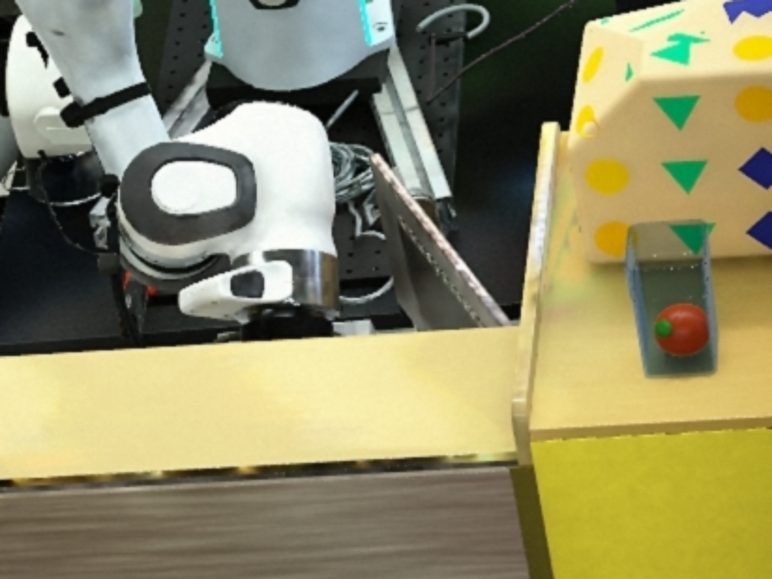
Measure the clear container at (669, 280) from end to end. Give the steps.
Actual span: about 12.0 cm
Edge pixels: (663, 221), (679, 378)
Span in pixels = sqrt((679 - 663)^2 + (378 - 221)^2) = 158 px
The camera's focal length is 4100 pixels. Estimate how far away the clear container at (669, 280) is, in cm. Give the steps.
Depth = focal length * actual span / span in pixels = 4100 * 12.0 / 158 = 311.4 cm
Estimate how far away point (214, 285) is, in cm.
329.1
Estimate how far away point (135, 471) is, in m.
3.17
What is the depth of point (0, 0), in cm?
476.5
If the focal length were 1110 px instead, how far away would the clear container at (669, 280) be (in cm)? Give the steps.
Depth = focal length * actual span / span in pixels = 1110 * 12.0 / 158 = 84.3 cm
